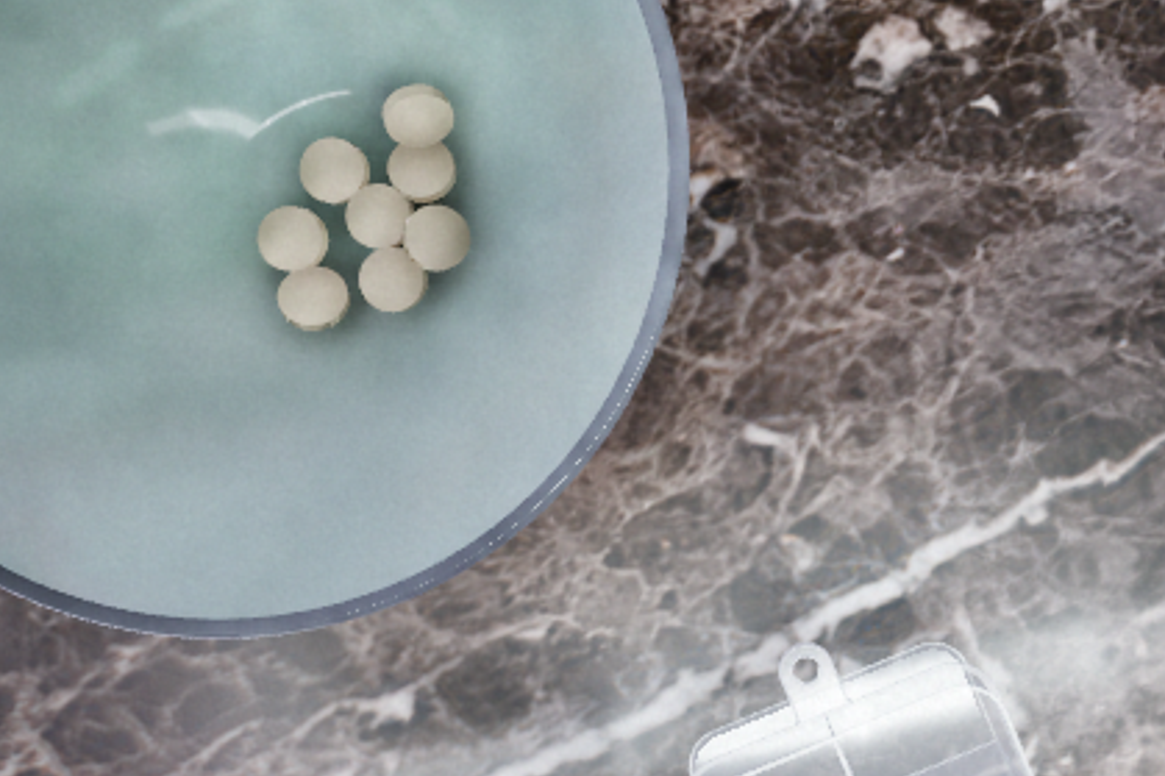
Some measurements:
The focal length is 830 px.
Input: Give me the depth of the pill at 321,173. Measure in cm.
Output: around 15.3 cm
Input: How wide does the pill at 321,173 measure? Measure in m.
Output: around 0.012 m
